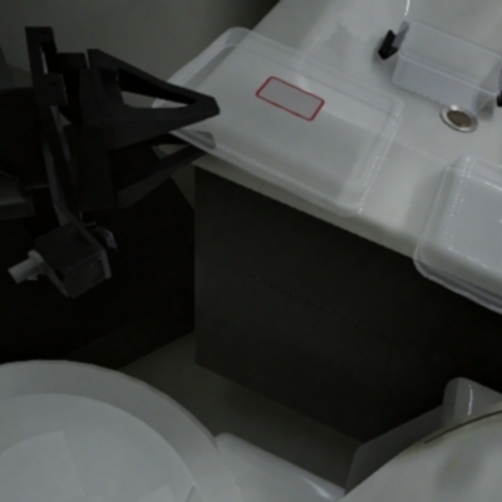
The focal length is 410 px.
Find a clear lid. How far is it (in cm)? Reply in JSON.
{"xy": [343, 142], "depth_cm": 28.4}
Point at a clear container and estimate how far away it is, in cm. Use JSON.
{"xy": [456, 78], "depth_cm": 59.6}
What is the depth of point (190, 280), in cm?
90.6
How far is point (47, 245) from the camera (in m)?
0.192
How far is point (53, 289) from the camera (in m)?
0.844
